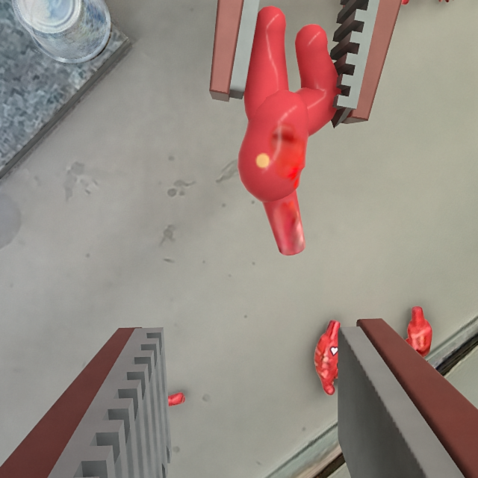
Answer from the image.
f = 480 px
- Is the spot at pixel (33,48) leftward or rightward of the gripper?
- left
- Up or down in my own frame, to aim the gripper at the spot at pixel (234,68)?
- up
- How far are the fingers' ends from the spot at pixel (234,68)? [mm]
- 60 mm
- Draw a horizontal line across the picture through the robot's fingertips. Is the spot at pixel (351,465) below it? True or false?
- true
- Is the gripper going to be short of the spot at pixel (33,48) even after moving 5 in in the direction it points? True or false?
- true
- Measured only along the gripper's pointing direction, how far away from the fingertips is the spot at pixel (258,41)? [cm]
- 3.6 cm
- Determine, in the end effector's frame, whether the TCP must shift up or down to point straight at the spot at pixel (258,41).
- up
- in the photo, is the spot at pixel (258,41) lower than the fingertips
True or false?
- false
